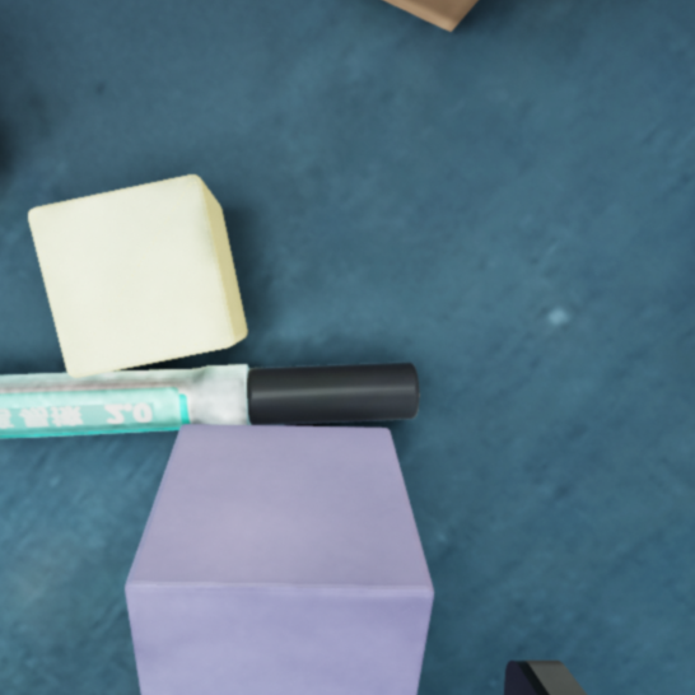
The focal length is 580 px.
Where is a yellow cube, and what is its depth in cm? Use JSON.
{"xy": [166, 248], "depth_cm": 11.4}
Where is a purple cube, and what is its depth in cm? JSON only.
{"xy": [309, 551], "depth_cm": 9.9}
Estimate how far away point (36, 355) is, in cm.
15.2
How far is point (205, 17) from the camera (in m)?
0.141
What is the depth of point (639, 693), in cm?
16.4
